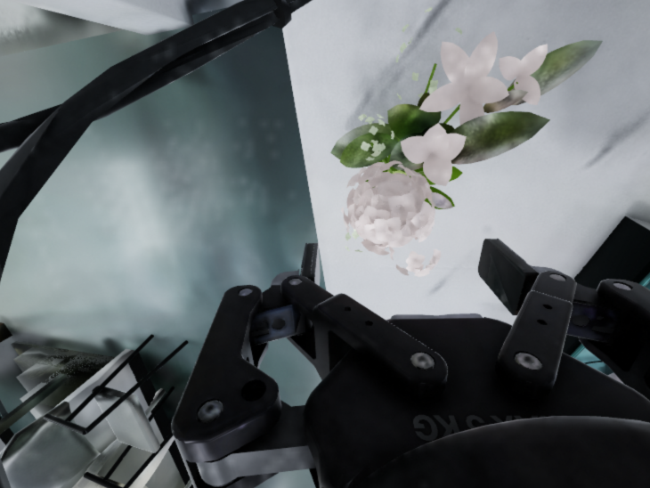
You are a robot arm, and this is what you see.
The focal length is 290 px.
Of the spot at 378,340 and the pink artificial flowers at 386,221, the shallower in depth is the spot at 378,340.
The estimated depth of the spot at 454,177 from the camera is 28.5 centimeters.
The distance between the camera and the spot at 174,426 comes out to 6.4 centimeters.
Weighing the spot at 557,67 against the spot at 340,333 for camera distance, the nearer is the spot at 340,333.
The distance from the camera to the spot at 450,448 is 4.0 centimeters.
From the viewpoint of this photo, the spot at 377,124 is 27.7 centimeters away.
